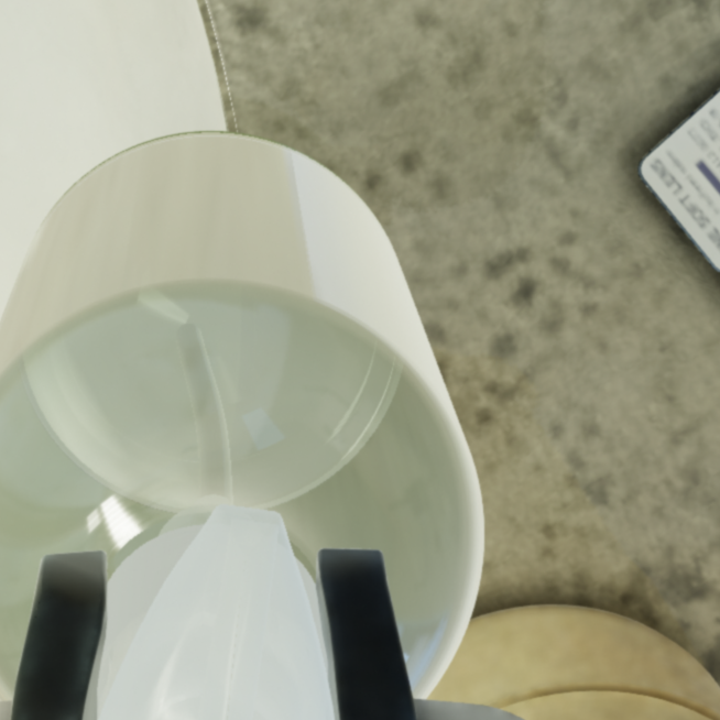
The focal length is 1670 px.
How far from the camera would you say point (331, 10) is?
In camera coordinates, point (331, 10) has a depth of 33.0 centimeters.
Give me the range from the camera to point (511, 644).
The estimated depth of point (511, 644) from the camera is 34.2 centimeters.
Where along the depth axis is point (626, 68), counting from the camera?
The camera sees point (626, 68) at a depth of 33.8 centimeters.
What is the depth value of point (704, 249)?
Relative to the camera, point (704, 249) sits at a depth of 33.9 centimeters.
